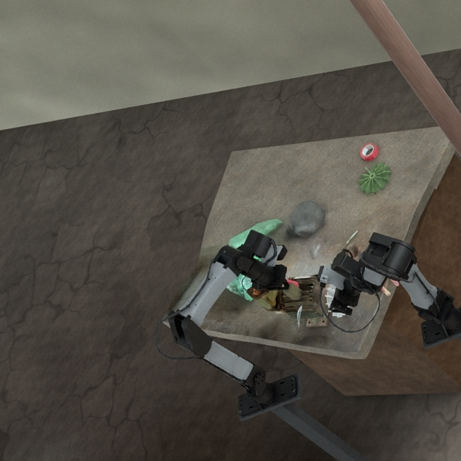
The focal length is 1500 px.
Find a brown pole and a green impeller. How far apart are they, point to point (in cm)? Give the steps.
Brown pole: at (386, 39), depth ≈ 333.9 cm
Green impeller: at (374, 176), depth ≈ 457.4 cm
Difference in the image plane ≈ 27.6 cm
Depth difference = 457.4 - 333.9 = 123.5 cm
Distance = sqrt(difference in the image plane^2 + depth difference^2) = sqrt(27.6^2 + 123.5^2) = 126.5 cm
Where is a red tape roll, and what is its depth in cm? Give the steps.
Position in the image: (376, 150)
Edge pixels: (363, 158), (375, 145)
Size in the image = sqrt((375 - 363)^2 + (158 - 145)^2) = 18 px
Physical size ≈ 5.5 cm
Distance = focal length * physical size / size in the image = 1500 * 5.5 / 18 = 458.3 cm
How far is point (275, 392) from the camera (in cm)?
437.6
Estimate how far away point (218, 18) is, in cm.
585.9
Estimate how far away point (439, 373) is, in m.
4.736
